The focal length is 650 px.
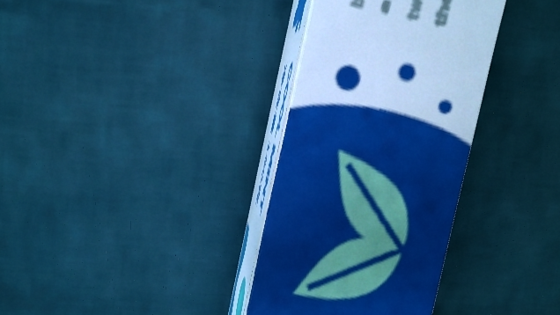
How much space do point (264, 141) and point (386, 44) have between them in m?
0.060

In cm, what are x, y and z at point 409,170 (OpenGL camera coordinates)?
(3.7, -0.4, -18.4)

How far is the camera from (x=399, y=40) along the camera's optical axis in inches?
7.09

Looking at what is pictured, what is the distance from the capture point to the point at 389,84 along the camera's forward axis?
0.181 meters

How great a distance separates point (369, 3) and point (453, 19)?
0.95 inches

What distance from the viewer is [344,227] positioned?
18.3 centimetres

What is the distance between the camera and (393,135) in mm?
183

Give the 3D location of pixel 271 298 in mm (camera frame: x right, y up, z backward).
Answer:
(-2, -40, -183)

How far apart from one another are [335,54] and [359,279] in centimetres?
6.3

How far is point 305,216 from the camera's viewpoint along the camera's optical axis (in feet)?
0.595

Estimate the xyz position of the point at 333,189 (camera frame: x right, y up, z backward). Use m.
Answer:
(0.015, -0.009, -0.182)

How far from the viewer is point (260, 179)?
8.34 inches

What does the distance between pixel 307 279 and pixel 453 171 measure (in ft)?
0.168

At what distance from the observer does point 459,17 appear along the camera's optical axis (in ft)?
0.596

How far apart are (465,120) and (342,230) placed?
1.84 inches

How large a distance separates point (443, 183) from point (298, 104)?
0.047 meters

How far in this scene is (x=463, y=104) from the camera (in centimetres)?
18.4

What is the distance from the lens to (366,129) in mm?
181
